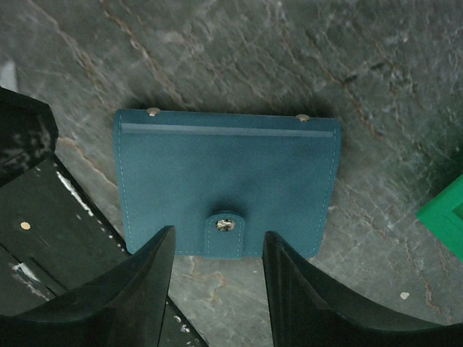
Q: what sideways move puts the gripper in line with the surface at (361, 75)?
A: right 0.068 m
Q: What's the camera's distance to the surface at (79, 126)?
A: 0.161 m
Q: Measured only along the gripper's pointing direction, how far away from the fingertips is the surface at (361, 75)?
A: 0.060 m
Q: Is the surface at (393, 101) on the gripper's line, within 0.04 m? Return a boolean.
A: false
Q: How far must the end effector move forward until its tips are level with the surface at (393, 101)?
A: 0.056 m
